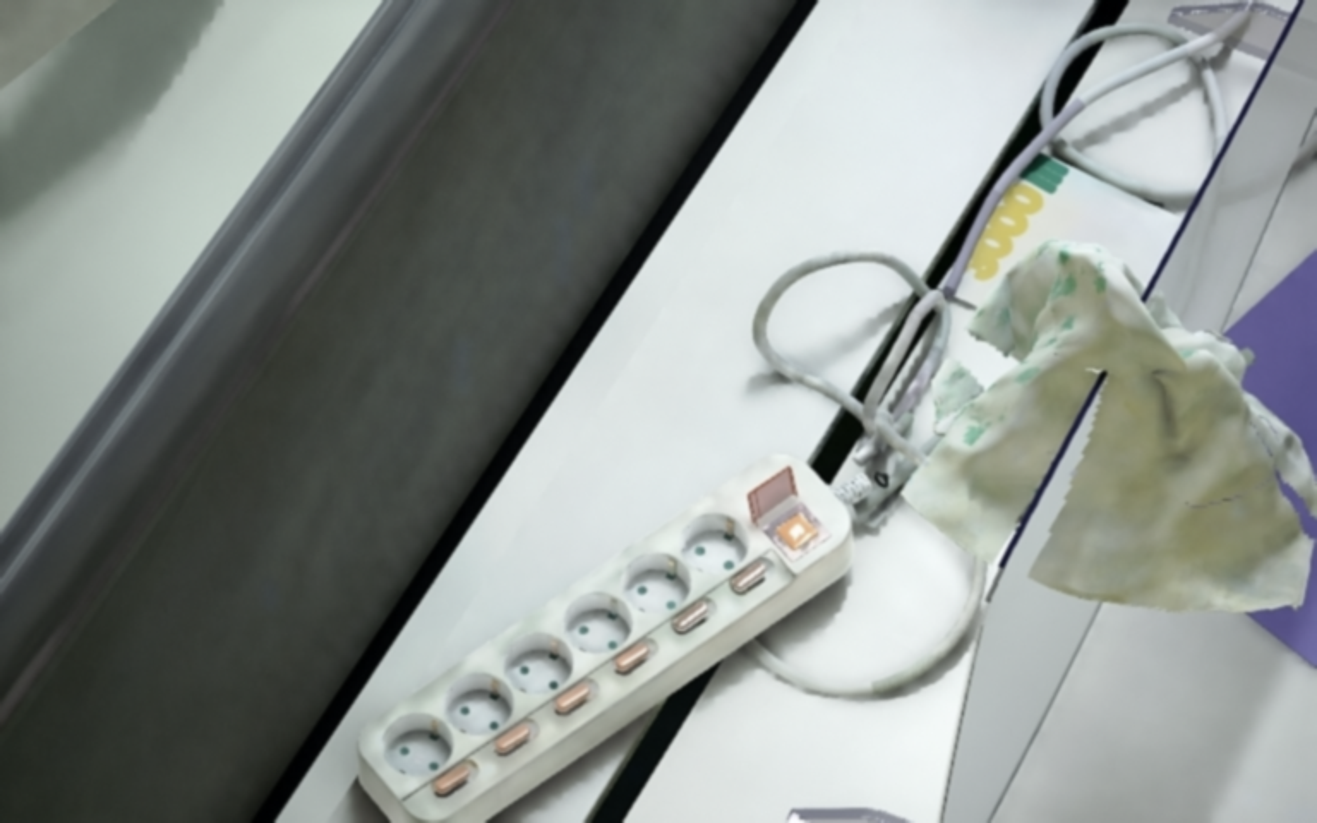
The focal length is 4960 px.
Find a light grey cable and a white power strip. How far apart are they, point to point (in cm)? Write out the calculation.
Light grey cable: at (1094, 38), depth ≈ 306.1 cm
White power strip: at (499, 746), depth ≈ 274.0 cm
Offset across the image ≈ 54.8 cm
Depth offset = 306.1 - 274.0 = 32.1 cm
Straight-line distance = √(offset across the image² + depth offset²) = √(54.8² + 32.1²) = 63.5 cm
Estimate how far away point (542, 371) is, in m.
2.937
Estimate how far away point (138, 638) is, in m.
2.472
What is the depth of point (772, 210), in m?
2.996
